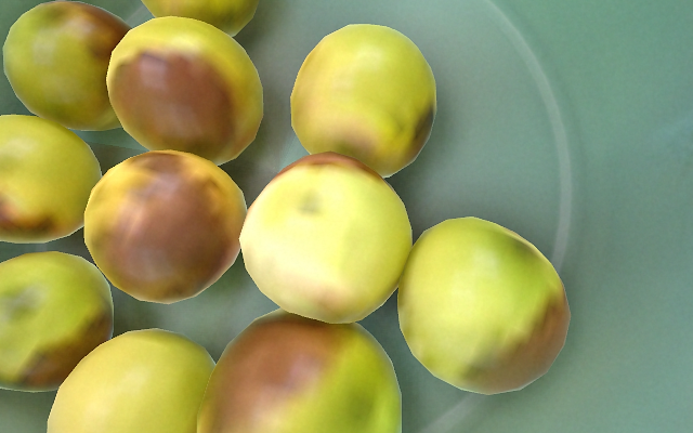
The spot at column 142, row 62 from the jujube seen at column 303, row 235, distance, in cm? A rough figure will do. 7
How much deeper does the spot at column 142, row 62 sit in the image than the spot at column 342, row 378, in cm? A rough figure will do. 2
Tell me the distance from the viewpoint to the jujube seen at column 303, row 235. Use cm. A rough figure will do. 9
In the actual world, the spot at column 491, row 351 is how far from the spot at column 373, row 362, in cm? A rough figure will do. 3
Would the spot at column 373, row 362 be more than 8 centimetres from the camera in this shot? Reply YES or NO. YES
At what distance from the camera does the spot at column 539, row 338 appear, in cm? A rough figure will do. 9
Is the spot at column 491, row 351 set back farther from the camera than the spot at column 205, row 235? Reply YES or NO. NO
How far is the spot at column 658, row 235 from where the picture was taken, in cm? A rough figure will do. 10
